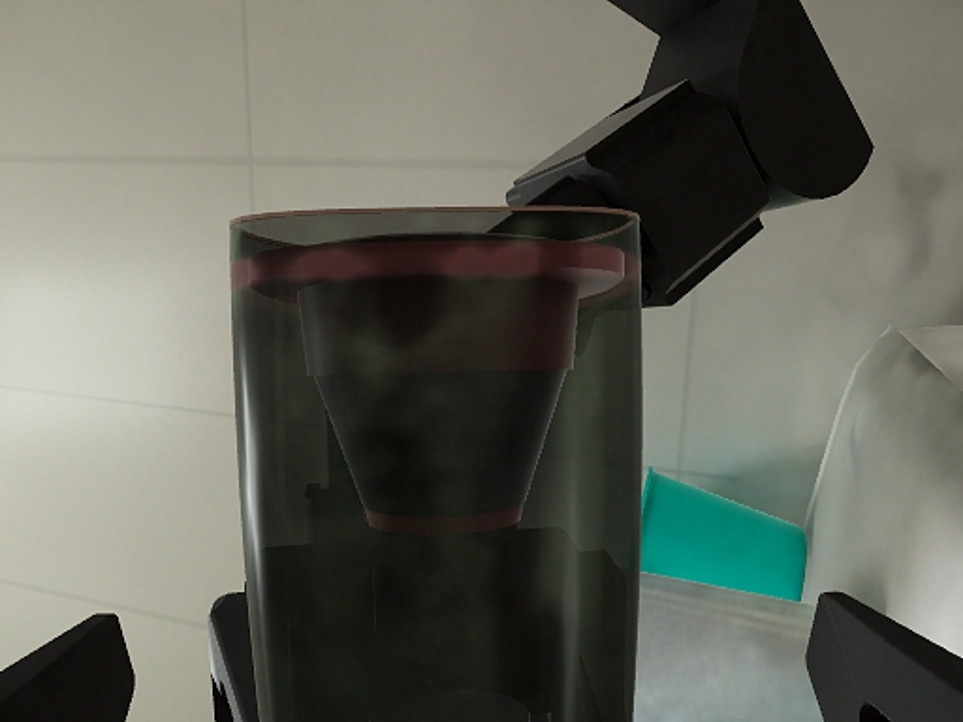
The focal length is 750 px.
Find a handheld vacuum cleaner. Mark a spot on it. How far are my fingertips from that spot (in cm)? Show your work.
Where the fingertips would meet: at (472, 636), depth ≈ 10.9 cm
Handheld vacuum cleaner: at (489, 557), depth ≈ 13.3 cm
Forward = object depth - fingertip depth = 13.3 - 10.9 = 2.4 cm
Right of the fingertips ≈ 0.3 cm
Down from the fingertips ≈ -0.5 cm
Distance = sqrt(forward^2 + right^2 + down^2) = sqrt(2.4^2 + 0.3^2 + (-0.5)^2) = 2.5 cm
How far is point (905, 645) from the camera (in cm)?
8.8
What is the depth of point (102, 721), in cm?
10.0
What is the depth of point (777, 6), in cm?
37.7
